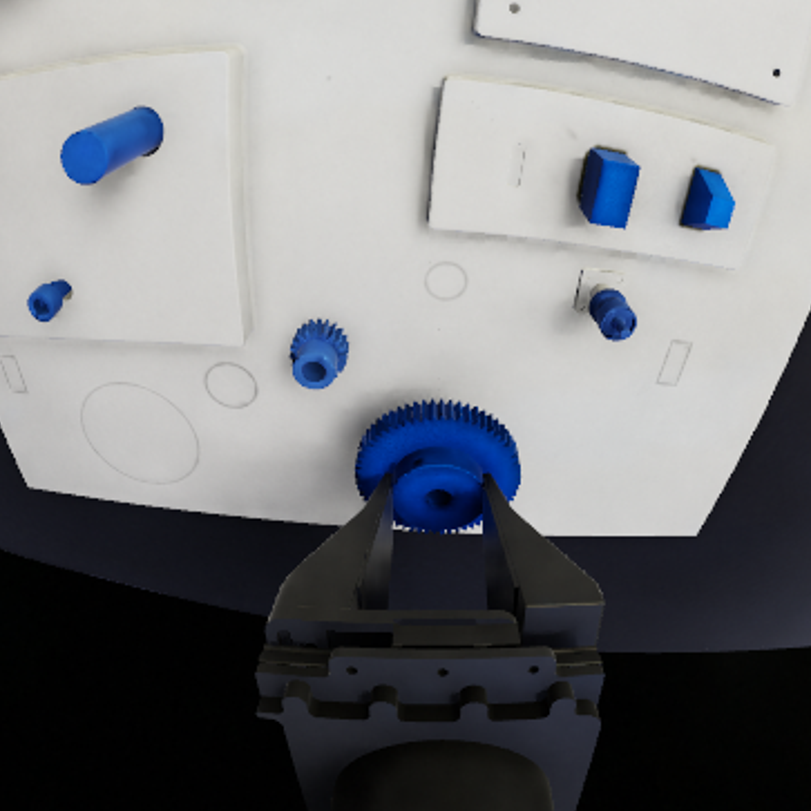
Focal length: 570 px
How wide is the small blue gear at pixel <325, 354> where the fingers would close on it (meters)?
0.021 meters

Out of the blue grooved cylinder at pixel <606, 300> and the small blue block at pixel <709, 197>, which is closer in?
the small blue block

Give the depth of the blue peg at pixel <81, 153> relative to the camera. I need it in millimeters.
122 millimeters

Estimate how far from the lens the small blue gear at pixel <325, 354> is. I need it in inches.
7.9 inches

